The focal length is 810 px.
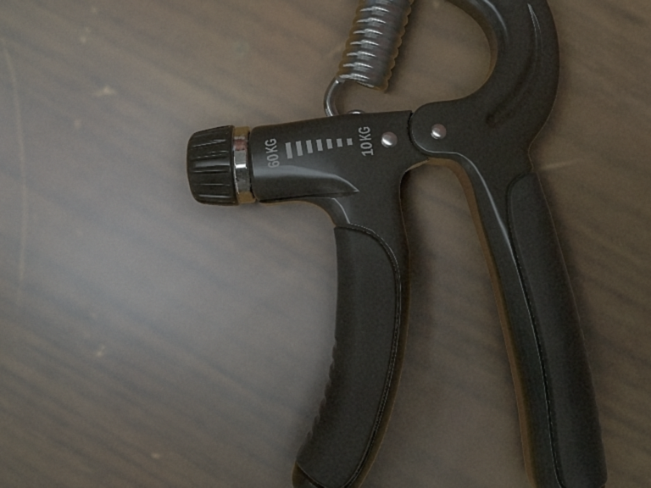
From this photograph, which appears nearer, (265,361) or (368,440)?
(368,440)

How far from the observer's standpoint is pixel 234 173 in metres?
0.210

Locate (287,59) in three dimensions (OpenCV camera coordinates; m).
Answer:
(-0.011, -0.052, 0.229)

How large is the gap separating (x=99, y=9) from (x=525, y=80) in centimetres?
11.9

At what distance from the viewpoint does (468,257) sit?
0.231m

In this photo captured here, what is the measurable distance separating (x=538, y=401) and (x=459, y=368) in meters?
0.028

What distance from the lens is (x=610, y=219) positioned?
23.1 centimetres

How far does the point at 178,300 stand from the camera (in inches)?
9.12

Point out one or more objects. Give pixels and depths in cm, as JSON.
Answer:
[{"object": "black grip strengthener", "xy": [512, 238], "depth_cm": 21.0}]

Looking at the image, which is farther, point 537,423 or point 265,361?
point 265,361

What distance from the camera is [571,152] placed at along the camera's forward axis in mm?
230

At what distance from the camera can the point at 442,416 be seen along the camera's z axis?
0.233m

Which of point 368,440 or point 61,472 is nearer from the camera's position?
point 368,440

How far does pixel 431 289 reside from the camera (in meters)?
0.231

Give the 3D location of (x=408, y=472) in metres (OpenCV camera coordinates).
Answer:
(0.024, 0.066, 0.233)

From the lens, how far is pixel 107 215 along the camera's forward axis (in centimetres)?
23.1

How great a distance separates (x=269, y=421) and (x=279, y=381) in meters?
0.012

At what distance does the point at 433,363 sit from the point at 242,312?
56 millimetres
